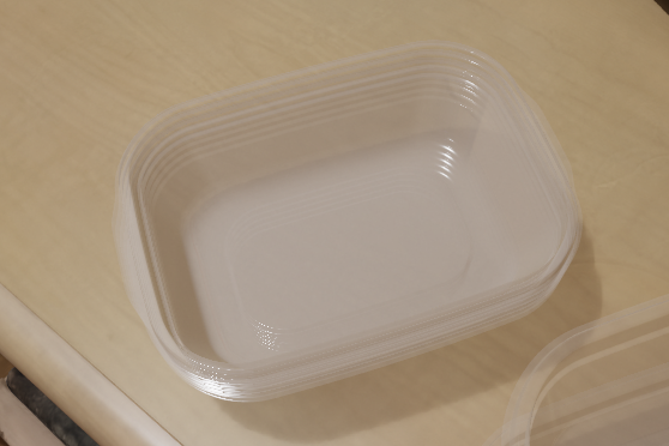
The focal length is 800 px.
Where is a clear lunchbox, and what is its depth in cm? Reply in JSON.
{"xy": [409, 228], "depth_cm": 41.9}
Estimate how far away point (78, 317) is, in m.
0.425
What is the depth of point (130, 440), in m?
0.397
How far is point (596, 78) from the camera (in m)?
0.502
